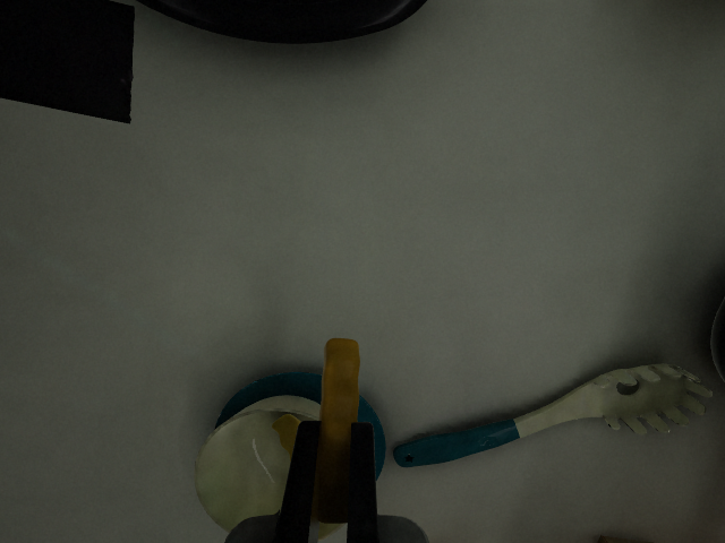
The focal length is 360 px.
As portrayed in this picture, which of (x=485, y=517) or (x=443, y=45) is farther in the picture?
(x=485, y=517)

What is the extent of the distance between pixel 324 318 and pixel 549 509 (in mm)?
193

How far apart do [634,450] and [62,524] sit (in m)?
0.363

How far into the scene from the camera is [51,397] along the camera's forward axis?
0.209 meters

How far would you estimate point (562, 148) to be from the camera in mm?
179

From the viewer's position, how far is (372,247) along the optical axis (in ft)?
0.622

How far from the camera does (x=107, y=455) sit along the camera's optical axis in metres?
0.219

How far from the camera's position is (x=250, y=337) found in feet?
0.661

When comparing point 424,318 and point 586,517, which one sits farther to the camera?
point 586,517

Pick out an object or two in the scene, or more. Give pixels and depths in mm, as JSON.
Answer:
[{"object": "toy fry", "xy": [332, 408], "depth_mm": 109}]

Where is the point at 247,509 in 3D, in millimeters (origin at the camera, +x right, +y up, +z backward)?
(-62, -128, -195)

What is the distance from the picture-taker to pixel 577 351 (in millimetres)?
206

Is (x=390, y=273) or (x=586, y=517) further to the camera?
(x=586, y=517)

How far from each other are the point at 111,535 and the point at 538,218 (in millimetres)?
326

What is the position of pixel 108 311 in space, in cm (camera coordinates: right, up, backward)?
(-13.8, -2.2, -19.7)

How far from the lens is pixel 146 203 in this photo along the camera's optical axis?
18.3 cm

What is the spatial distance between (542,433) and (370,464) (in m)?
0.170

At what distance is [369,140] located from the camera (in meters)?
0.177
